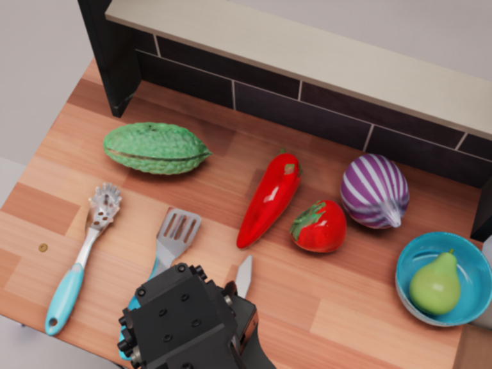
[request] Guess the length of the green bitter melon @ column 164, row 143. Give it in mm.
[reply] Approx. 90mm
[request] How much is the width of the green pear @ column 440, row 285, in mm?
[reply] Approx. 37mm
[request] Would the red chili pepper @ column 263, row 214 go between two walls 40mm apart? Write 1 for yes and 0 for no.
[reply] 1
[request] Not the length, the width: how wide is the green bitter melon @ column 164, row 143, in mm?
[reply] Approx. 43mm
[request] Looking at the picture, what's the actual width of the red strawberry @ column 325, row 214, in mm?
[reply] Approx. 44mm
